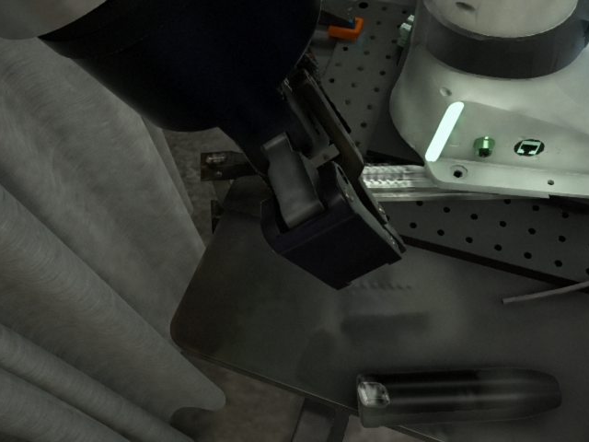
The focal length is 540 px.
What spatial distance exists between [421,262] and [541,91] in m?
0.175

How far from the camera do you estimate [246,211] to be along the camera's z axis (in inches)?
21.13

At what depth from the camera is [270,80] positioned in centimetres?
15.3

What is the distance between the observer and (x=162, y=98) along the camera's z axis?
0.489ft

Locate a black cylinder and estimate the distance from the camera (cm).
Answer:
(430, 401), 40.6 cm

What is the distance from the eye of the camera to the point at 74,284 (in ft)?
1.959

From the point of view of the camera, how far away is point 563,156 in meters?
0.469

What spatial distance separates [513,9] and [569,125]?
118mm

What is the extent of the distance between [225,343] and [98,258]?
1.398 ft

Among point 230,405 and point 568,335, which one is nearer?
point 568,335

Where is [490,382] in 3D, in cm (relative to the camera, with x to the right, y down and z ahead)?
(14.6, 12.1, 41.0)

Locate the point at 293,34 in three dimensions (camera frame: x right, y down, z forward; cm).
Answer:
(0.0, -5.2, 15.0)

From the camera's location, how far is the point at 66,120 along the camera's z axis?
0.706 meters

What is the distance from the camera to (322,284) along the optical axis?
499mm

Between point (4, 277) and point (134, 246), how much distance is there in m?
0.372

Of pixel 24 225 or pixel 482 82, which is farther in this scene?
pixel 24 225

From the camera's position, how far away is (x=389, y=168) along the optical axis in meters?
0.509

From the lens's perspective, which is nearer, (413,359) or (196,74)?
(196,74)
